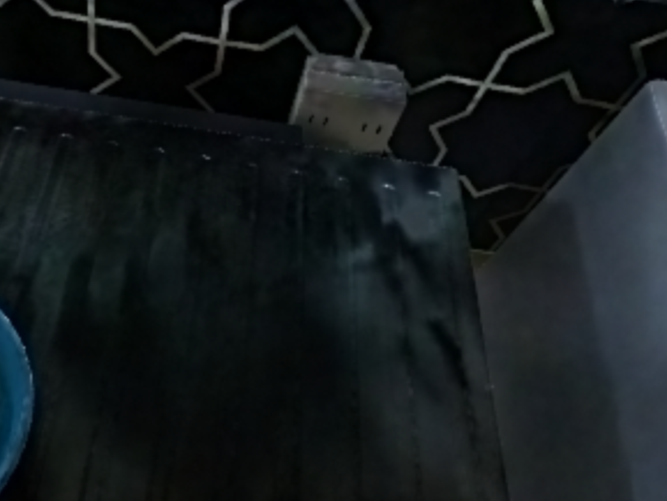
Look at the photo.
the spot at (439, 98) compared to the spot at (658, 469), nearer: the spot at (658, 469)
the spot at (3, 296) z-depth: 296 mm
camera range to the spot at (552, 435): 458 mm
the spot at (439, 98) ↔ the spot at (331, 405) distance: 326 mm
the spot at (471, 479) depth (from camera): 320 mm
